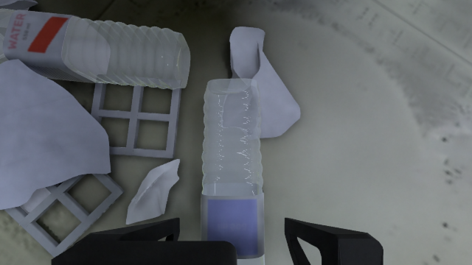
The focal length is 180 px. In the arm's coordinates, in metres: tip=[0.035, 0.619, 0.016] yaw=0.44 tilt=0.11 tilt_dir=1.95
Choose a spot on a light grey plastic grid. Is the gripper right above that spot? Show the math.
Light grey plastic grid: at (84, 216)
Spot straight below the gripper: (232, 211)
Offset right in the image ≈ -0.148 m
Offset up in the image ≈ -0.002 m
Image right, in the arm's axes = (cos(yaw), sin(yaw)) = (cos(0.44), sin(0.44)) = (0.905, 0.426)
Image up, in the arm's axes = (-sin(yaw), cos(yaw)) = (-0.426, 0.905)
Move = offset right × image right + offset up × image up = -0.148 × (0.905, 0.426) + (-0.002) × (-0.426, 0.905) = (-0.133, -0.065) m
New position = tip + move = (0.035, 0.619) + (-0.133, -0.065) = (-0.098, 0.554) m
Length of the move = √((-0.133)² + (-0.065)²) = 0.148 m
Lined up (within 0.02 m)? 0.148 ≥ 0.02, so no
